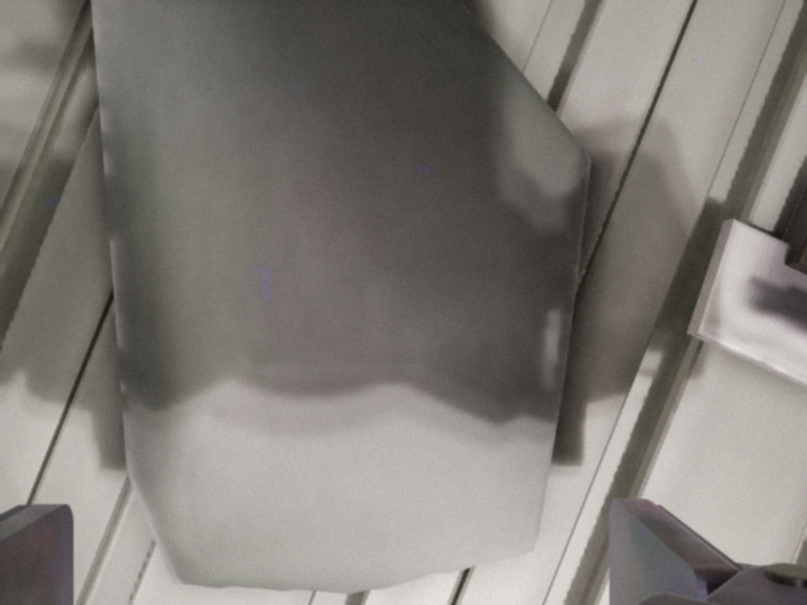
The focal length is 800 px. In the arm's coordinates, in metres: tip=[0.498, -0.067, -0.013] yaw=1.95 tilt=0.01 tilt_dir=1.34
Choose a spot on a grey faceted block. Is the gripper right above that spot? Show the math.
Grey faceted block: pixel (334, 334)
Where the gripper would land: (350, 527)
Error right in the image ≈ -0.003 m
Error up in the image ≈ 0.036 m
Image right, in the arm's axes = (cos(yaw), sin(yaw)) = (cos(1.95), sin(1.95)) = (-0.370, 0.929)
Image up, in the arm's axes = (-sin(yaw), cos(yaw)) = (-0.929, -0.370)
Move = error right × image right + error up × image up = -0.003 × (-0.370, 0.929) + 0.036 × (-0.929, -0.370) = (-0.032, -0.016) m
New position = tip + move = (0.498, -0.067) + (-0.032, -0.016) = (0.466, -0.083) m
Distance to move = √((-0.032)² + (-0.016)²) = 0.036 m
Lined up (within 0.02 m)? 0.036 ≥ 0.02, so no
